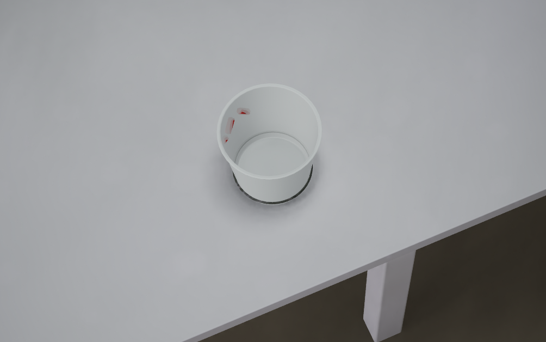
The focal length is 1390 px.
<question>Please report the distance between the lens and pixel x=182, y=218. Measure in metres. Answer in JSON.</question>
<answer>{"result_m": 1.63}</answer>
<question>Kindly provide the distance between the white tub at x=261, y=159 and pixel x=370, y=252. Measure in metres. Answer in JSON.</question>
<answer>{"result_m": 0.17}</answer>
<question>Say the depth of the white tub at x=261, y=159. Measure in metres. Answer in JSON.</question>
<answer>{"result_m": 1.66}</answer>
